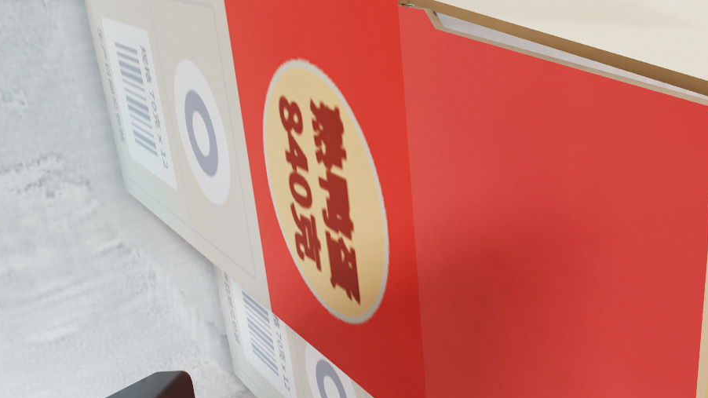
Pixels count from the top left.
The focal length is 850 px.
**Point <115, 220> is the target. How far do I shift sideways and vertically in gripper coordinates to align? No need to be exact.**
Left 5 inches and down 2 inches

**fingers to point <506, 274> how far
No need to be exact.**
About 1 inch

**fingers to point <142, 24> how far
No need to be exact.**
About 8 inches

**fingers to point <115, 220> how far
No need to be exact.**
About 11 inches

